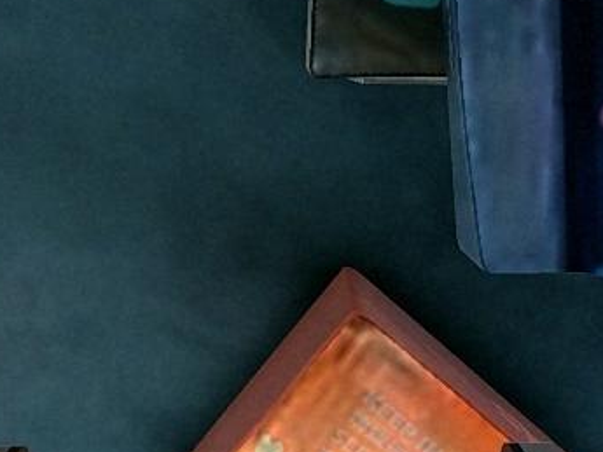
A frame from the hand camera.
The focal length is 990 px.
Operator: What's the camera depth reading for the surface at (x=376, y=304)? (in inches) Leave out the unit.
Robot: 9.6
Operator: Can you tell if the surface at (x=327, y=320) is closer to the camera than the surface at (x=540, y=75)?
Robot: no
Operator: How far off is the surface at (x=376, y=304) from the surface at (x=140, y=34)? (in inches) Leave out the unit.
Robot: 3.7
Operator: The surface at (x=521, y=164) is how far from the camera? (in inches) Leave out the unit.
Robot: 6.4
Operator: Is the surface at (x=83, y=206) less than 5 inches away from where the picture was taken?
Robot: no
